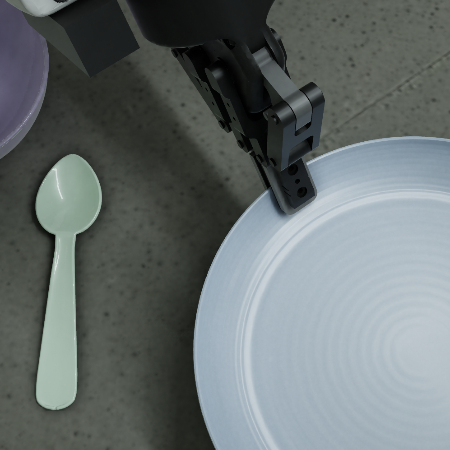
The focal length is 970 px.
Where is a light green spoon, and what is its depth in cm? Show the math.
Position in the image: (78, 208)
Edge pixels: (41, 406), (74, 154)
Size in pixels = √((74 − 41)² + (406 − 154)²) = 254 px
True size ≈ 15.7 cm
Depth = focal length × true size ÷ size in pixels = 970 × 15.7 ÷ 254 = 60.0 cm
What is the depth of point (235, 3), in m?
0.440
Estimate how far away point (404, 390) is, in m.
0.503
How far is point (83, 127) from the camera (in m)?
0.642
